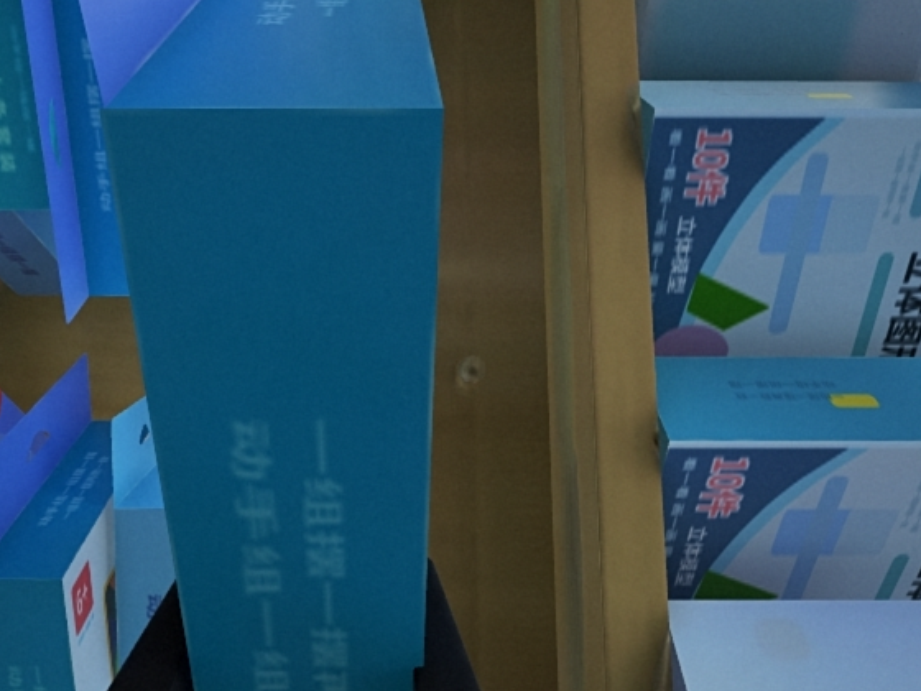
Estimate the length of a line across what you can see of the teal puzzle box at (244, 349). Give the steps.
True size ≈ 2.6 cm
Edge pixels: (141, 367), (435, 316)
Size in the image = √((435 − 141)² + (367 − 316)²) = 298 px
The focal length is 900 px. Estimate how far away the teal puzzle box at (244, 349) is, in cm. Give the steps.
Distance = focal length × true size / size in the image = 900 × 2.6 / 298 = 7.9 cm
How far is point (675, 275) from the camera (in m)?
0.376
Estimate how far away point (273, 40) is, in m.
0.087
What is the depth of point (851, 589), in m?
0.372
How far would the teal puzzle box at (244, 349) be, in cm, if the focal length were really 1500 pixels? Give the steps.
Distance = focal length × true size / size in the image = 1500 × 2.6 / 298 = 13.1 cm
